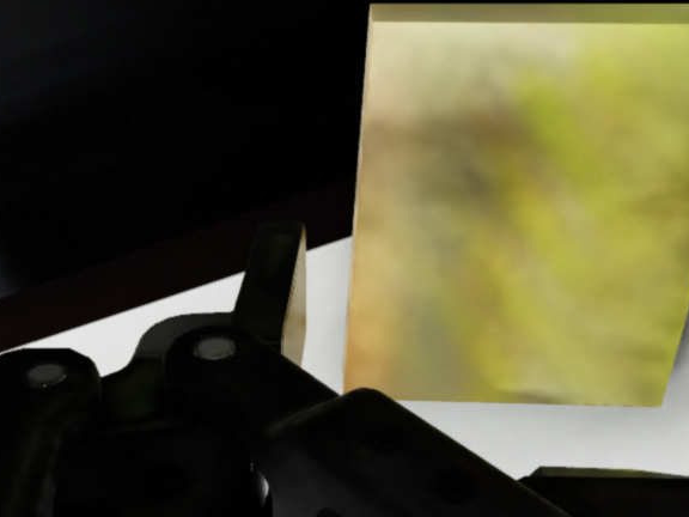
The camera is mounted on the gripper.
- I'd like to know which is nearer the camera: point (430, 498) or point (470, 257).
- Point (430, 498)
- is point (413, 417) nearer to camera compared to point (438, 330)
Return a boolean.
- True
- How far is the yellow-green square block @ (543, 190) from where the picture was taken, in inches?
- 7.9 in
